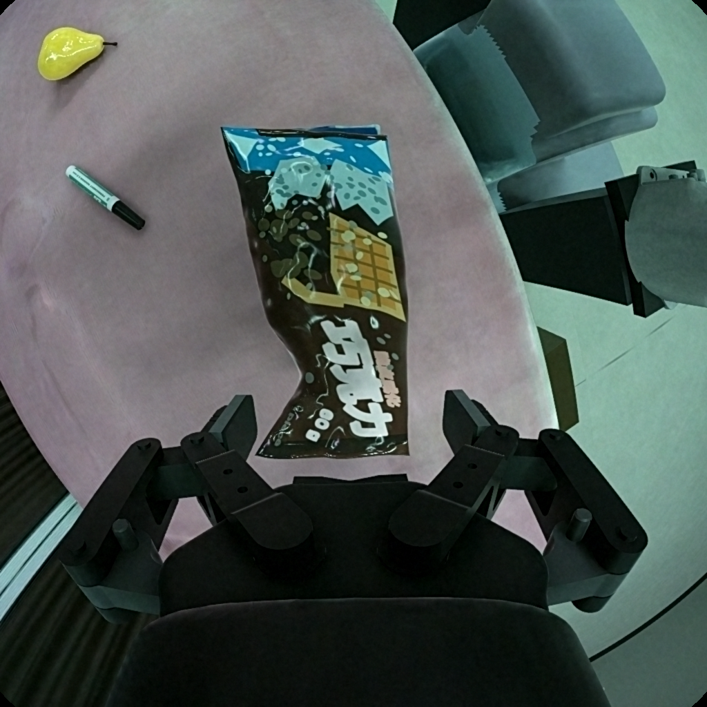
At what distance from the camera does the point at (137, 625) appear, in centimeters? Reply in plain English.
Close to 38 centimeters.
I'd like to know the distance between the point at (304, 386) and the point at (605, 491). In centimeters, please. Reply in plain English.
roughly 15 centimeters
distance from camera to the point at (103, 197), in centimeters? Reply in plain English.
I'd estimate 26 centimeters.
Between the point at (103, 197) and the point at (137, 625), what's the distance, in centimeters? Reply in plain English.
Best guess: 68 centimeters.
